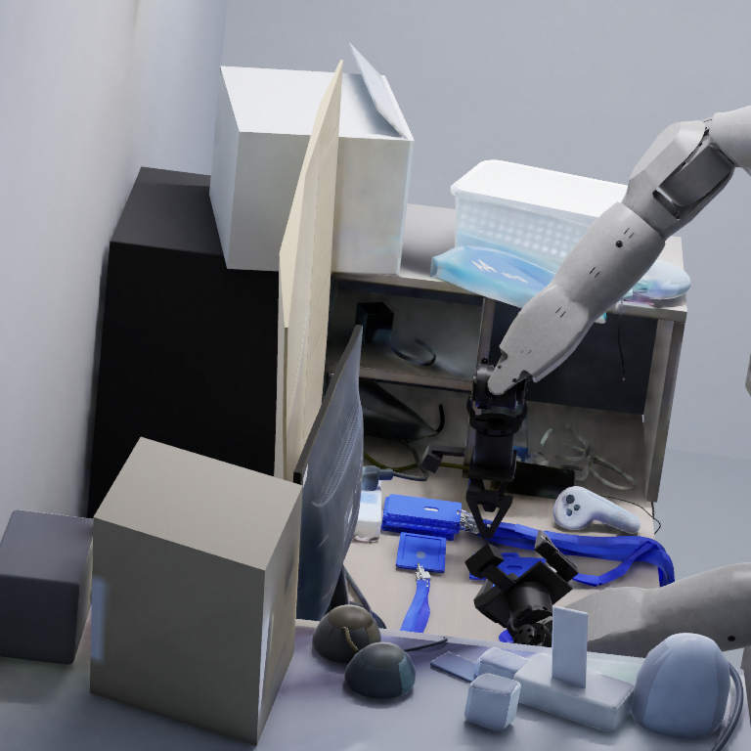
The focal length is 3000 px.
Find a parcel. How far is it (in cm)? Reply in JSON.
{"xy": [205, 531], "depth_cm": 313.3}
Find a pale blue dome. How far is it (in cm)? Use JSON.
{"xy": [667, 695], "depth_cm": 326.2}
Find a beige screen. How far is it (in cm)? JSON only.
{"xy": [308, 231], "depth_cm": 407.3}
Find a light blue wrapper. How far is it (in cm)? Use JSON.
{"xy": [488, 278], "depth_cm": 449.7}
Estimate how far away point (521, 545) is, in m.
4.476
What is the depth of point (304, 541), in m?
3.840
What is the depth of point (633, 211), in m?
4.327
